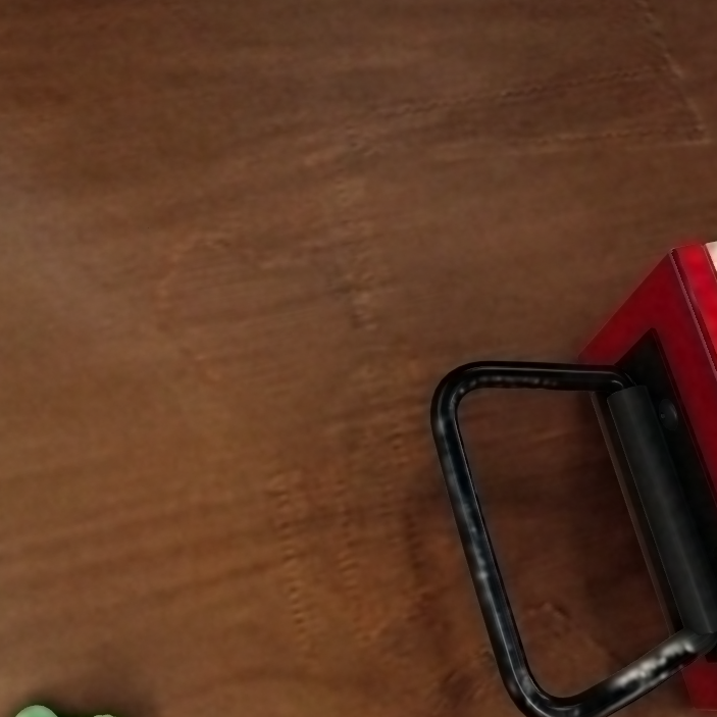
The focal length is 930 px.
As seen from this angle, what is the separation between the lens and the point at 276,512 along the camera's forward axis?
29.1 centimetres

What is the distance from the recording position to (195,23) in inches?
13.75

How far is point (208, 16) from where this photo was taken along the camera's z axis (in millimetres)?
351

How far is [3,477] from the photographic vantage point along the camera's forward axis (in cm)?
28.9

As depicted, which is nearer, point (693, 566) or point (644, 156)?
point (693, 566)

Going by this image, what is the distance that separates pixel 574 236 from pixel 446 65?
84mm

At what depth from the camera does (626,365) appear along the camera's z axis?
0.886ft

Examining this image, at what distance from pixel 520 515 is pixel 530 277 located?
0.08m

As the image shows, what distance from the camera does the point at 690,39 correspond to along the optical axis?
1.190ft

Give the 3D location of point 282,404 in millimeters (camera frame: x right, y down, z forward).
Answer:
(-25, 15, 302)

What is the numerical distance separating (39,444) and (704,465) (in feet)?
0.64

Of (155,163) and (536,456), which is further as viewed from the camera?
(155,163)

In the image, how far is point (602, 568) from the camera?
11.46 inches

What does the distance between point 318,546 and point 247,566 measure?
2.2cm

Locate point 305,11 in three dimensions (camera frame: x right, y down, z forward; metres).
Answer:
(-0.021, -0.134, 0.355)

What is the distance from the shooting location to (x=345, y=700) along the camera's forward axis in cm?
27.4
